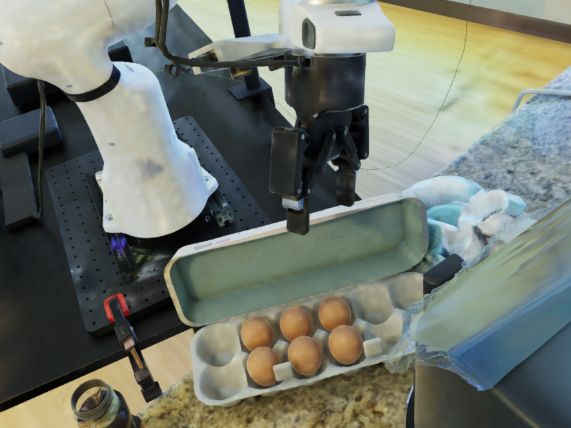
Confirm or deny: the egg near (347, 345) is wider than 2 cm.
Yes.
What is the depth value of the egg near (347, 345)?
64.0 cm.
